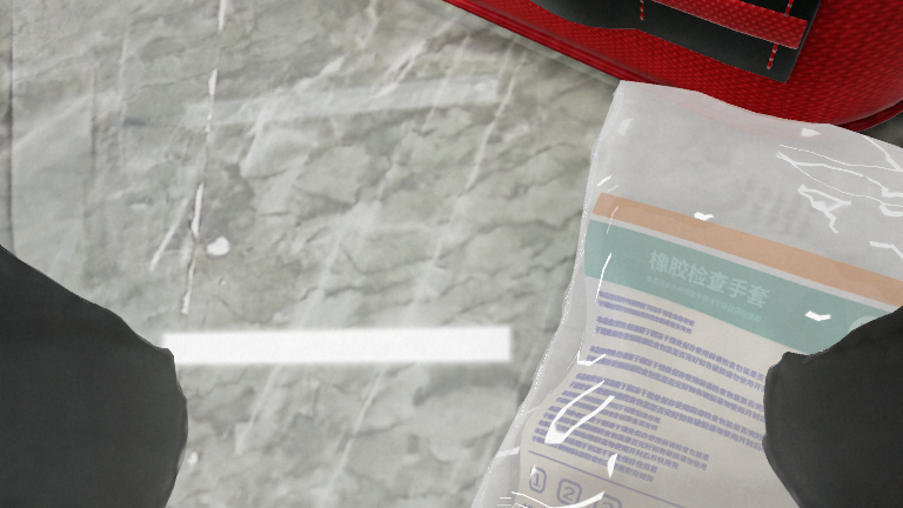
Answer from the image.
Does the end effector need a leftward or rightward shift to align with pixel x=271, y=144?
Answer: Left.
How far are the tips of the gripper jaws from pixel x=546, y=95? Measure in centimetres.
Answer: 12.2 centimetres.
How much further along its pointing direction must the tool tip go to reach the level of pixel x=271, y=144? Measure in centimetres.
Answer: 13.0 centimetres.
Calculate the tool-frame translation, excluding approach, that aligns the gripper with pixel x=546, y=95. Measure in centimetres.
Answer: Right 2.3 centimetres, then up 1.9 centimetres.
